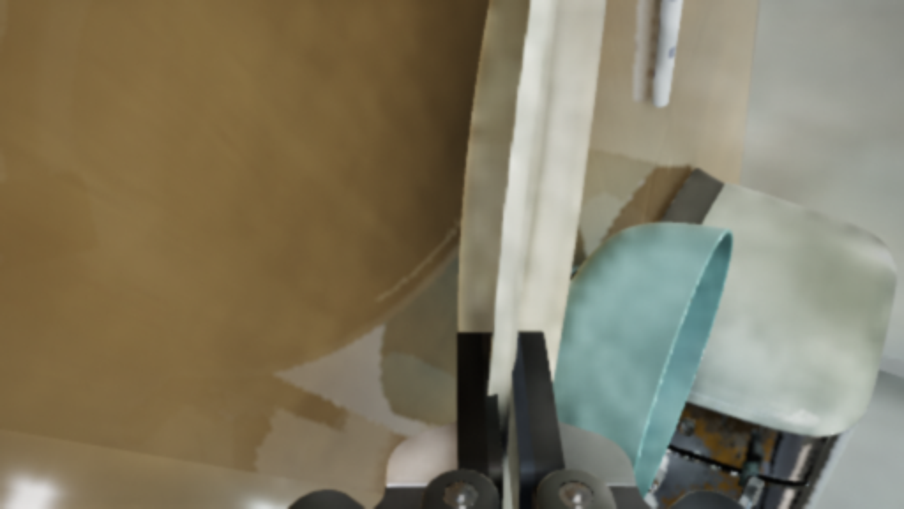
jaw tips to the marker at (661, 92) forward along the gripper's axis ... 322mm
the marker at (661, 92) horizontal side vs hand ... right
